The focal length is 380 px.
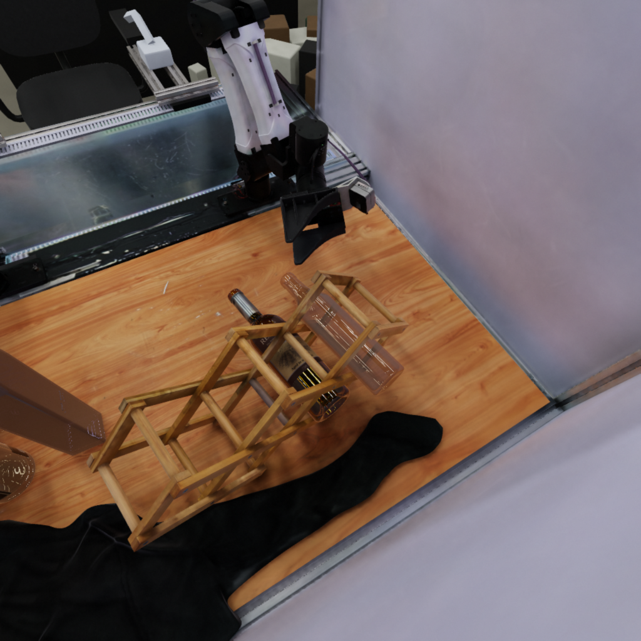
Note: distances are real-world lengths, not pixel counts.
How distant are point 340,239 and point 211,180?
1.276 feet

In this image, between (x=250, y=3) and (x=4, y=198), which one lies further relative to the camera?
(x=4, y=198)

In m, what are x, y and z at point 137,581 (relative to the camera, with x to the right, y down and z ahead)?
(-0.259, 0.370, 0.535)

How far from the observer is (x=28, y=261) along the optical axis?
2.721 ft

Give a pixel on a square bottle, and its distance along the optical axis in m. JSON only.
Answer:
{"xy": [82, 430], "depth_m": 0.587}

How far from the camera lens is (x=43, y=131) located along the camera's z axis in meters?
1.071

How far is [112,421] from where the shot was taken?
67.4cm

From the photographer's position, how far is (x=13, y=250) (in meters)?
0.859

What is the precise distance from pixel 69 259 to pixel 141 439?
53.5 centimetres

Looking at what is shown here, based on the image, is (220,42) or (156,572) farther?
(220,42)

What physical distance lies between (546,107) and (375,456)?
1.988 feet

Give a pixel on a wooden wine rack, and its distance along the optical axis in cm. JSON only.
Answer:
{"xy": [135, 415], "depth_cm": 44.5}

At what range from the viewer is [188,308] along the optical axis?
79.8 cm

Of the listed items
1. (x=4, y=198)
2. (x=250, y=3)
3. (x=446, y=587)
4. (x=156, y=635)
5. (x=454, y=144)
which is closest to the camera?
(x=446, y=587)

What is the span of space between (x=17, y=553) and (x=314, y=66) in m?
2.394

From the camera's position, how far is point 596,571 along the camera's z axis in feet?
0.425

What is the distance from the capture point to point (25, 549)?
562mm

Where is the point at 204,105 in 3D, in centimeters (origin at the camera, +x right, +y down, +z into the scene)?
(-35.7, -66.2, 116.4)

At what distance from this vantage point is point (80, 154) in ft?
3.373
